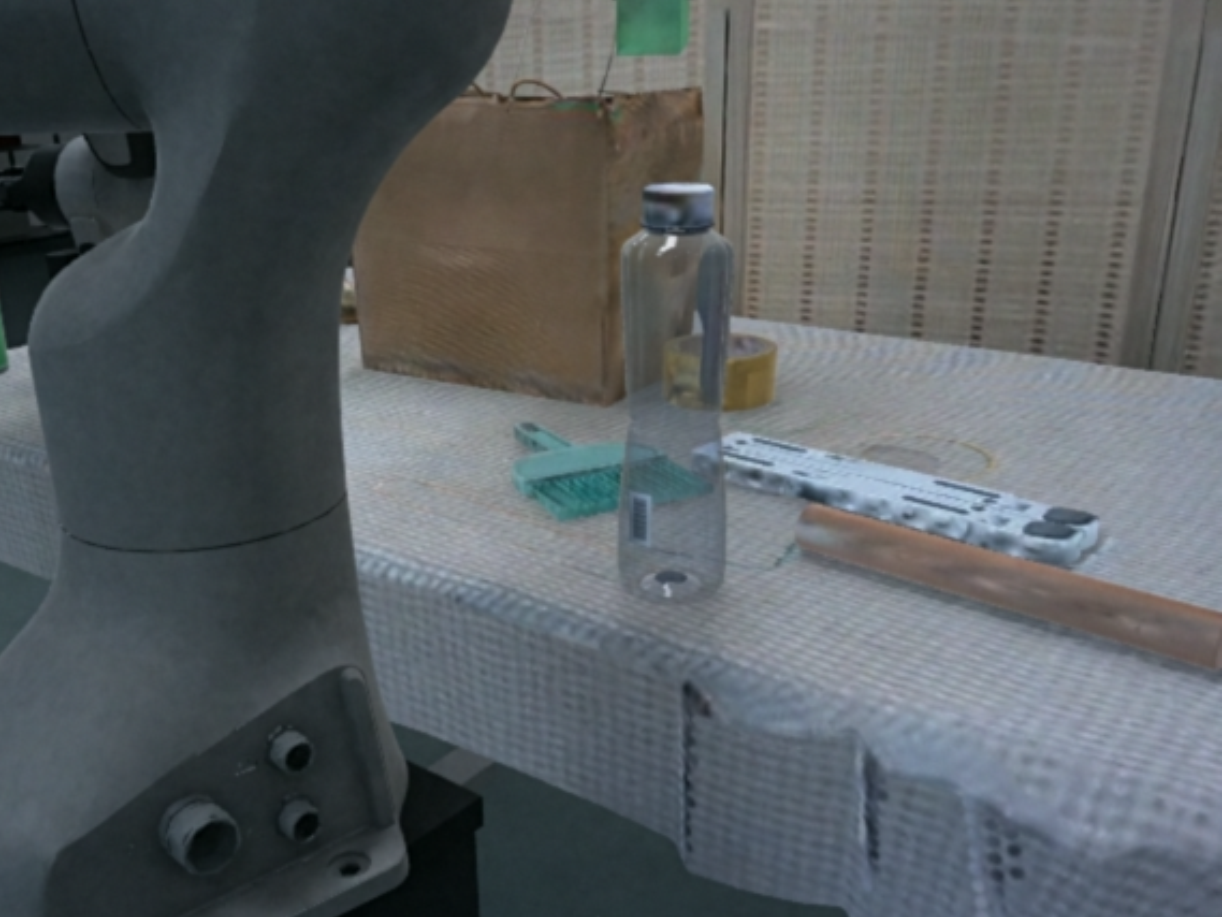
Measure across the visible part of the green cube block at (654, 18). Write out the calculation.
Actual span ≈ 6.2 cm
Edges: (616, 18), (688, 18)
Apparent span = 688 − 616 = 72 px
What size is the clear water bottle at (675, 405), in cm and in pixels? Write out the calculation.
Actual span ≈ 21.3 cm
Edges: (672, 605), (678, 227)
Apparent span = √((678 − 672)² + (605 − 227)²) = 378 px
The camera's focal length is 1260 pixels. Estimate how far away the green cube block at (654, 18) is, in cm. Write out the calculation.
Depth = focal length × actual span ÷ apparent span = 1260 × 6.2 ÷ 72 = 108.5 cm
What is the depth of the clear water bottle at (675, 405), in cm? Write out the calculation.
Depth = focal length × actual span ÷ apparent span = 1260 × 21.3 ÷ 378 = 71.0 cm
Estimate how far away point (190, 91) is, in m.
0.387
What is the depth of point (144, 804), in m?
0.435
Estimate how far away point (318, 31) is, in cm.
37.9
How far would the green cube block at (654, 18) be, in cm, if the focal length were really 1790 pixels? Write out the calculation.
Depth = focal length × actual span ÷ apparent span = 1790 × 6.2 ÷ 72 = 154.1 cm
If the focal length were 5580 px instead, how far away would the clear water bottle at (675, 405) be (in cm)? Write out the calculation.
Depth = focal length × actual span ÷ apparent span = 5580 × 21.3 ÷ 378 = 314.4 cm
